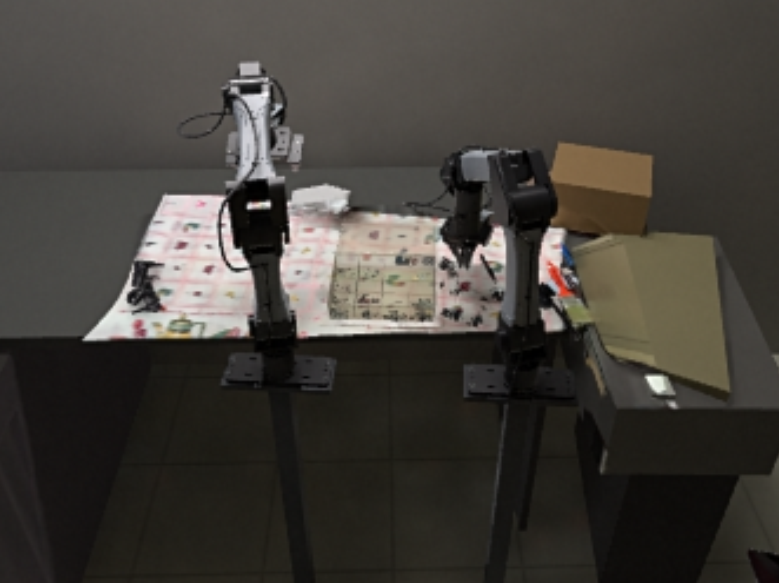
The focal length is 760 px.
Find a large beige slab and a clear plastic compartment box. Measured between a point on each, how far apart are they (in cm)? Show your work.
Large beige slab: pixel (650, 287), depth ~ 165.0 cm
Clear plastic compartment box: pixel (398, 280), depth ~ 163.2 cm
Gap across the image ~ 54.4 cm
Depth gap = 165.0 - 163.2 = 1.8 cm
Total distance = sqrt(gap across the image**2 + depth gap**2) = sqrt(54.4**2 + 1.8**2) = 54.4 cm
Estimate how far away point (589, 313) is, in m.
1.60
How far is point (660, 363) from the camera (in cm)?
147.4
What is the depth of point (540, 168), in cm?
128.4
